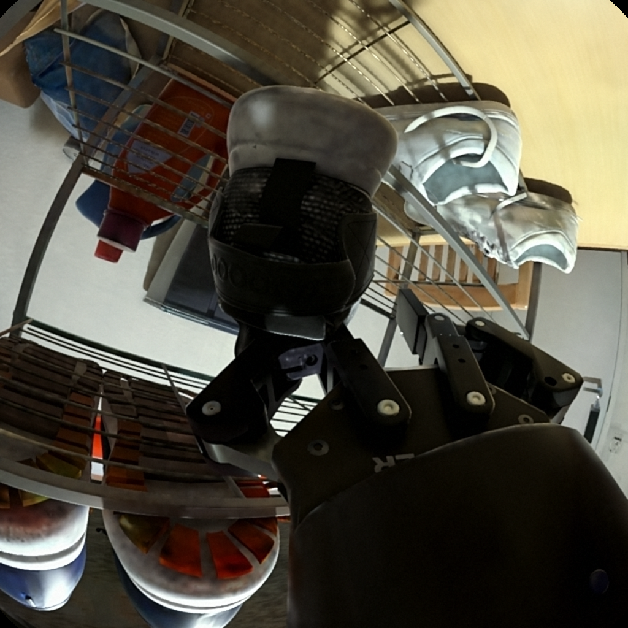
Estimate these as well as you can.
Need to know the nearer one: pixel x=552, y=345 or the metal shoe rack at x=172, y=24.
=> metal shoe rack at x=172, y=24
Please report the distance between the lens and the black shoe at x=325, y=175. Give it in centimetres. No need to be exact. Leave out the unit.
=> 9
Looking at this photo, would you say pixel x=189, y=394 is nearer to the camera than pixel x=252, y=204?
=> no
